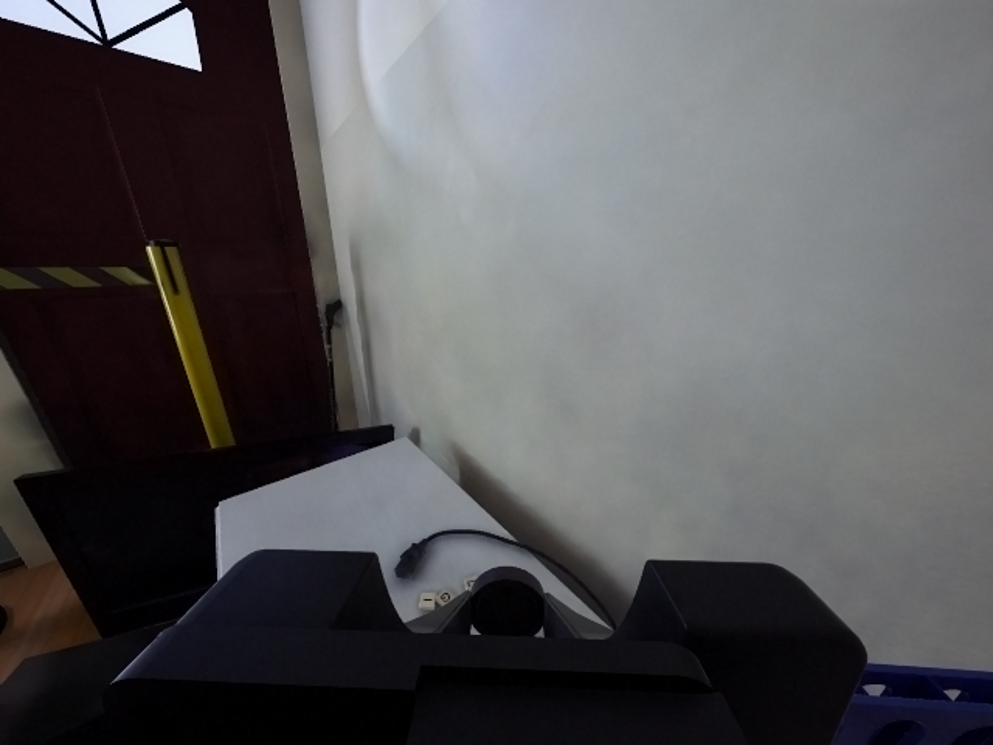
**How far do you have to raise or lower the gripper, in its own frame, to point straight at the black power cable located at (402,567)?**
Go 242mm down.

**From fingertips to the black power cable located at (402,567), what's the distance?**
Estimated at 366mm.

